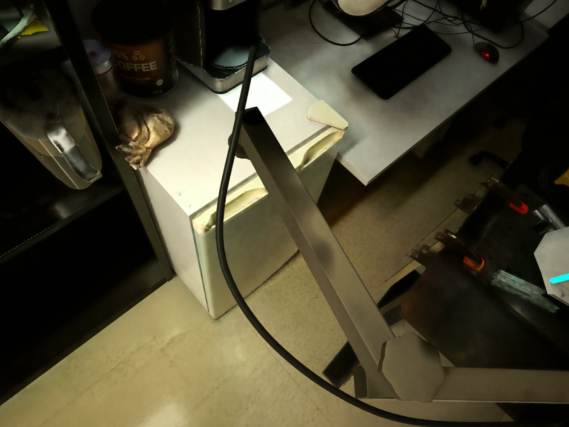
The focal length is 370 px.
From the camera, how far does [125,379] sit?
4.426ft

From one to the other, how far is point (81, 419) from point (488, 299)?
53.08 inches

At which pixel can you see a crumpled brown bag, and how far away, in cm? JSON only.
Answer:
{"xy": [134, 124], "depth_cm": 79.6}

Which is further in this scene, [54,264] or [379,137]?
[54,264]

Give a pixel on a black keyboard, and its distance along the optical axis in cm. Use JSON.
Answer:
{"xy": [418, 51], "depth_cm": 135.3}

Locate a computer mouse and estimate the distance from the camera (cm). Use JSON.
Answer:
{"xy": [490, 57], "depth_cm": 139.7}

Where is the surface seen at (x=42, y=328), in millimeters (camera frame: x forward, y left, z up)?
(1339, 879, -419)

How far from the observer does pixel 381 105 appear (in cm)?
121.3

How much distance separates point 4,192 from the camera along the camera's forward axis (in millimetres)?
864

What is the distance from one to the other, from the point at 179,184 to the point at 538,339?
31.08 inches

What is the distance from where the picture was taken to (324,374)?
1.350m

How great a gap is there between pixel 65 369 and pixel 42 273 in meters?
0.375

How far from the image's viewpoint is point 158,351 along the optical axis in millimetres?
1408

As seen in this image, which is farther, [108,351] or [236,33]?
[108,351]

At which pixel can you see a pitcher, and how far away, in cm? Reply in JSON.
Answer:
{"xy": [83, 161], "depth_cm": 72.7}

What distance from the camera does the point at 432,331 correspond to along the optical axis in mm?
681

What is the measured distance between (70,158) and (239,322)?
3.256 feet

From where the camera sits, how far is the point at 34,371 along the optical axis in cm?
127.4

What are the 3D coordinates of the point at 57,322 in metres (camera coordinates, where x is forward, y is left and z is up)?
(1.356, 0.836, -0.401)

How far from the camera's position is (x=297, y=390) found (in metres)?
1.408

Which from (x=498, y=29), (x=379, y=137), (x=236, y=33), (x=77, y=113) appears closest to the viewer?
(x=77, y=113)
